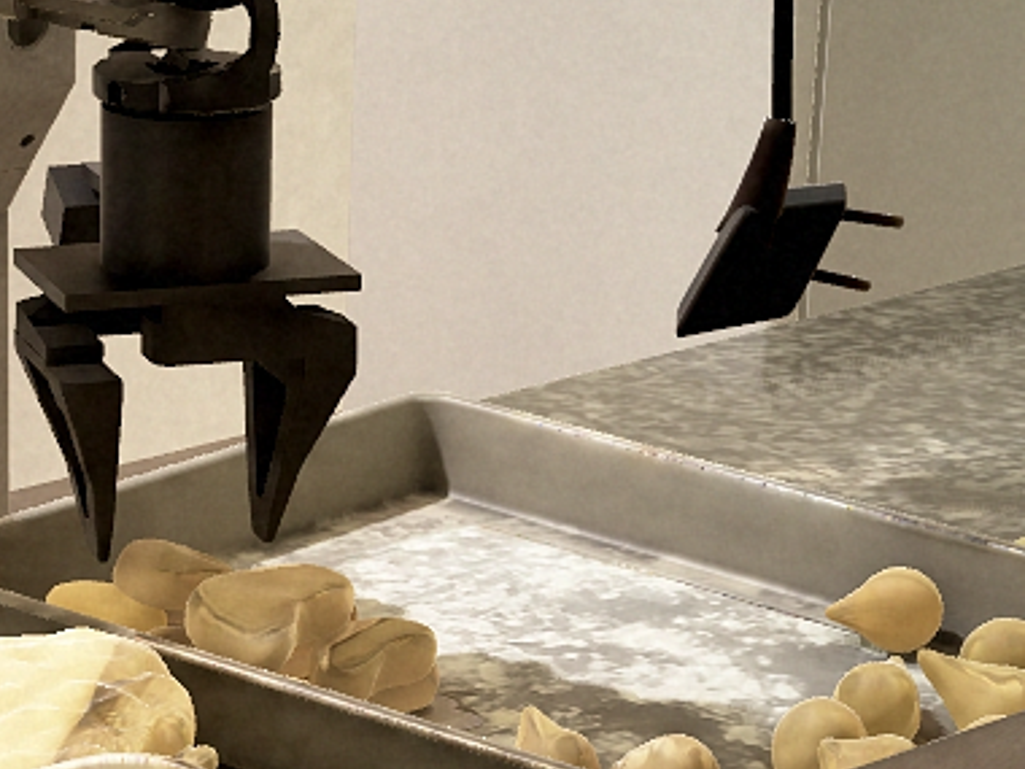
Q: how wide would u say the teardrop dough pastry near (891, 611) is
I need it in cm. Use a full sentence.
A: From the image, the width of the teardrop dough pastry near (891, 611) is estimated at 3 centimetres.
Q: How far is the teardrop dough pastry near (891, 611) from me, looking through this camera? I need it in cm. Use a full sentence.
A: The z-distance from the camera to the teardrop dough pastry near (891, 611) is 129 centimetres.
